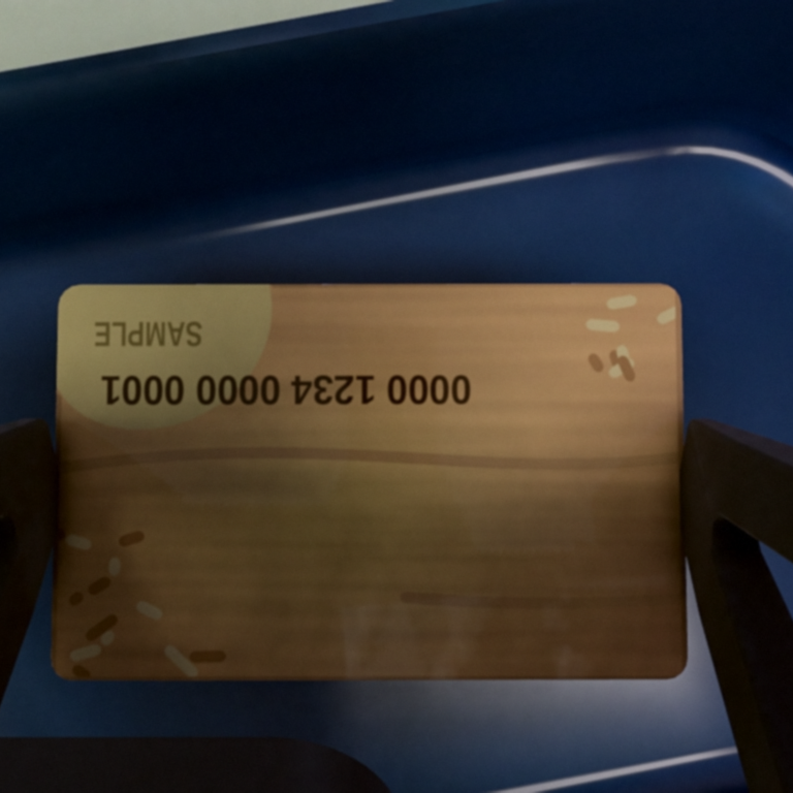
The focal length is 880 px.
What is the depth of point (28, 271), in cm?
20.3
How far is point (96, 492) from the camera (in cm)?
12.2
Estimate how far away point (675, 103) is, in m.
0.195
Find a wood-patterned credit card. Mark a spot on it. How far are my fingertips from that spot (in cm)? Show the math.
Where the fingertips would meet: at (368, 460), depth ~ 12.1 cm
Wood-patterned credit card: at (294, 519), depth ~ 12.2 cm
Ahead = object depth - fingertip depth = 12.2 - 12.1 = 0.1 cm
Right of the fingertips ~ -1.0 cm
Down from the fingertips ~ 0.8 cm
Distance = sqrt(ahead**2 + right**2 + down**2) = sqrt(0.1**2 + (-1.0)**2 + 0.8**2) = 1.3 cm
